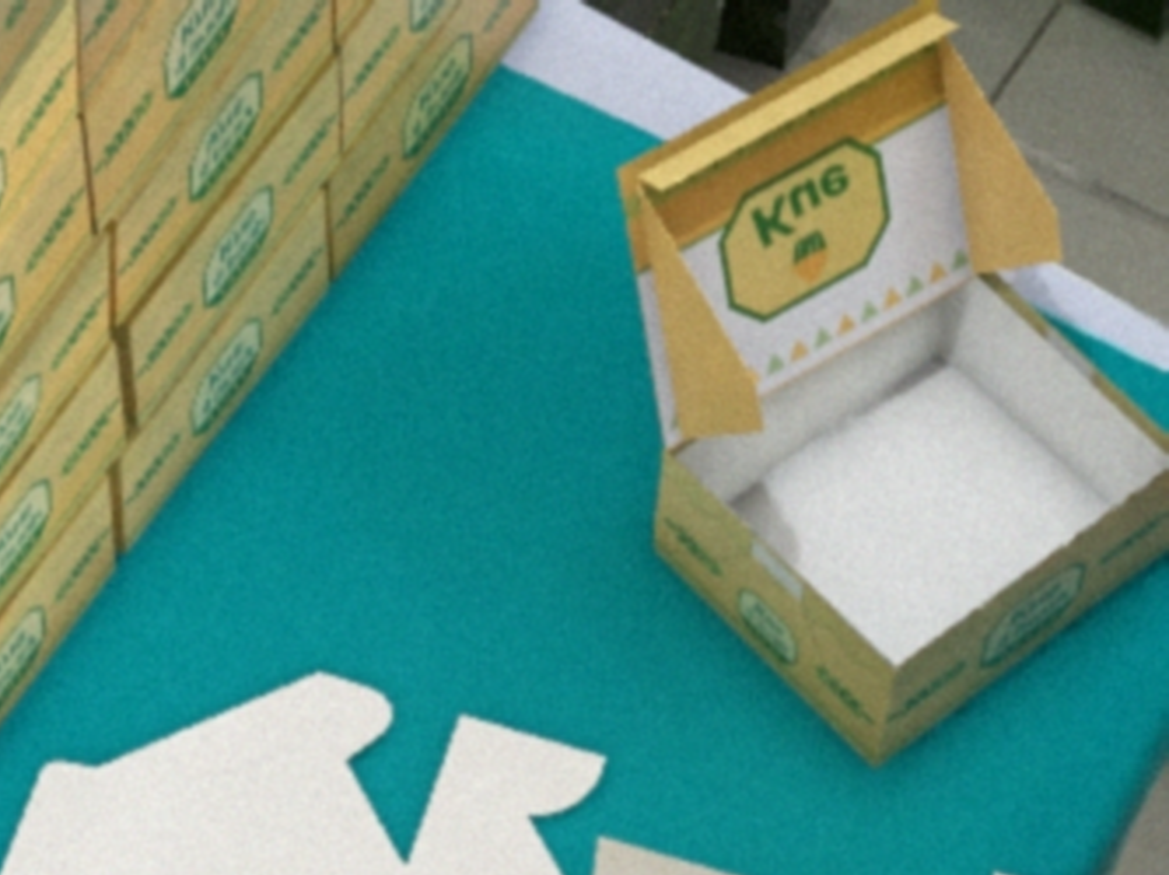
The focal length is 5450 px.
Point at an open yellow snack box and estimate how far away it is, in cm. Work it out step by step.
Location: (820, 218)
Endpoints: (715, 115), (1007, 667)
Apparent span = √((1007 − 715)² + (667 − 115)²) = 624 px
Physical span ≈ 23.4 cm
Distance from the camera = focal length × physical span ÷ apparent span = 5450 × 23.4 ÷ 624 = 204.4 cm
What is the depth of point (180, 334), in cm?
196.4
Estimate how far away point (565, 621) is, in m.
2.009
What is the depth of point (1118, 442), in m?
1.988
